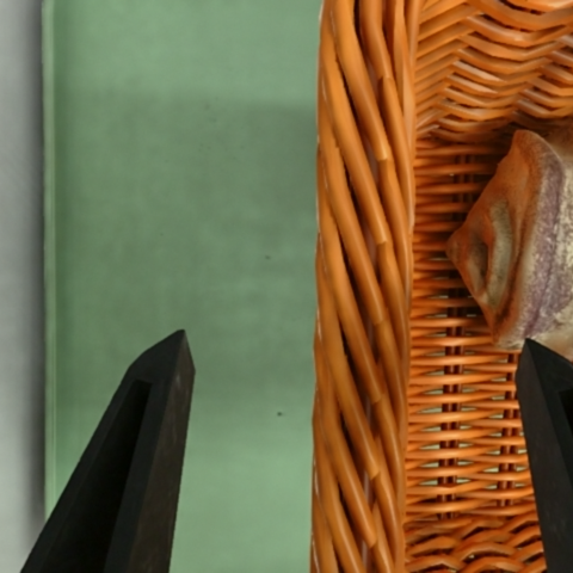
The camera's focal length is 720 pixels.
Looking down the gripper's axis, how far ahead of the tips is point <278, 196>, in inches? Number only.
6
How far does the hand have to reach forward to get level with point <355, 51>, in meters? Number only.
0.04
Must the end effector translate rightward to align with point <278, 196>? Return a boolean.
false
